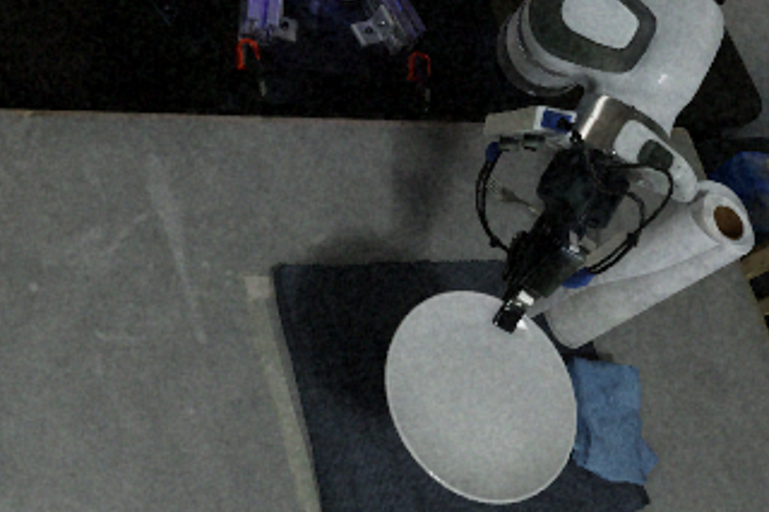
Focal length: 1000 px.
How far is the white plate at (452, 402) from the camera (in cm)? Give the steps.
Physical span ≈ 19.5 cm
Edge pixels: (403, 319), (557, 473)
Span in the image = sqrt((557 - 403)^2 + (473 - 319)^2) = 218 px
Depth = focal length * physical span / span in the image = 1000 * 19.5 / 218 = 89.4 cm
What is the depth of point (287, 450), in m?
1.052
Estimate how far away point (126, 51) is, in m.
1.222
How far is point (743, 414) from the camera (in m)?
1.314
